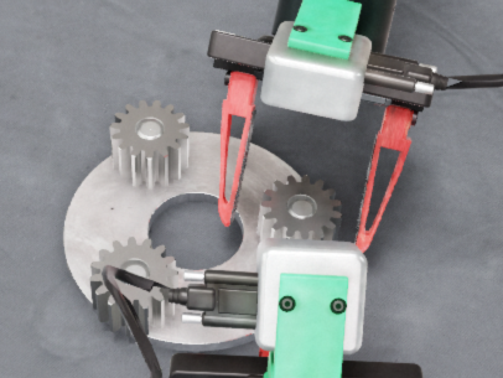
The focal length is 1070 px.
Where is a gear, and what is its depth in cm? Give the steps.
Location: (128, 153)
Edge pixels: (149, 106), (149, 189)
Span in pixels = 189 - 106 = 83 px
Physical span ~ 4.5 cm
Distance = focal length * physical span / span in pixels = 1070 * 4.5 / 83 = 58.0 cm
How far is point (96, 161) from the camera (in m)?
0.597
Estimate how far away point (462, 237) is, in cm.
58.4
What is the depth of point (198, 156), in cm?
59.4
